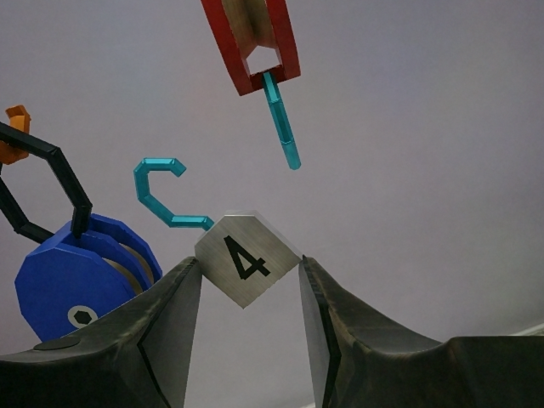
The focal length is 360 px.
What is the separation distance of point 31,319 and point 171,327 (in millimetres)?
69

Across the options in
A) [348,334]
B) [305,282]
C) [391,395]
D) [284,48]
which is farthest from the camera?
[305,282]

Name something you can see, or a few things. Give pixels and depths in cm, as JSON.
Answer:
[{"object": "tag", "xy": [243, 272], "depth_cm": 14.4}, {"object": "single block", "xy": [257, 28], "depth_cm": 10.5}]

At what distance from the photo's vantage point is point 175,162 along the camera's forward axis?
132 millimetres

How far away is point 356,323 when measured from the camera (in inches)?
3.28

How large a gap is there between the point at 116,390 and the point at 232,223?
74mm

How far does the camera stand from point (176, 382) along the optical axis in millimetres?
111

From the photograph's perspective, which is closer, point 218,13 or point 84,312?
point 218,13

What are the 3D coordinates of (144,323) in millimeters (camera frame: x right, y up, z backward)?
(-30, -28, -86)

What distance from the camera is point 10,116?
0.133m

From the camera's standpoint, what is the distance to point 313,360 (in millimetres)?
117

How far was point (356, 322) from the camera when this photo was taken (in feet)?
0.275

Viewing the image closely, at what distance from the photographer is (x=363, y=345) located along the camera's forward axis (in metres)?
0.066

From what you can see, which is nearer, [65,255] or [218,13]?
[218,13]

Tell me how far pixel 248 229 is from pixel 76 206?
63 millimetres

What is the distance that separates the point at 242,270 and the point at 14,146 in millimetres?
92

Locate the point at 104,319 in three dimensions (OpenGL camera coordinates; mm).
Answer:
(-40, -28, -88)

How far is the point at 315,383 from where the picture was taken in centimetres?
11.5
